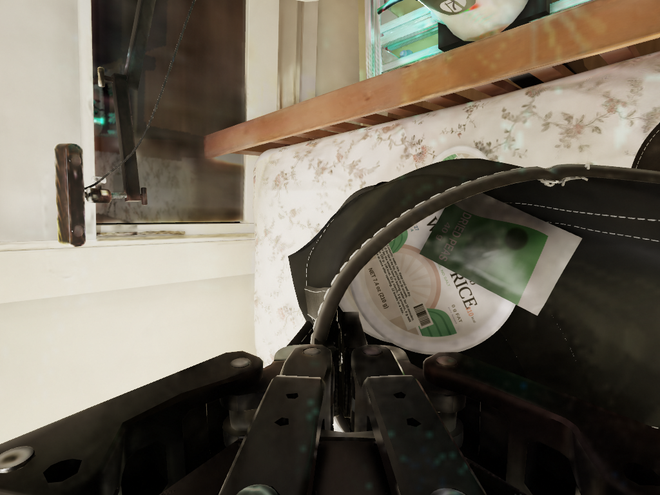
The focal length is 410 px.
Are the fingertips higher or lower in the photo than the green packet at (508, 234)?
Lower

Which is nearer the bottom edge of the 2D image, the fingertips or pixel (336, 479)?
Pixel (336, 479)

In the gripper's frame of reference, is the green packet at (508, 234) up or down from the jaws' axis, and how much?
1.8 centimeters up

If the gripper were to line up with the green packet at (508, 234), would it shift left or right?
Right

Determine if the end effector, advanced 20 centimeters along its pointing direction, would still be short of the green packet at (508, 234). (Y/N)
N

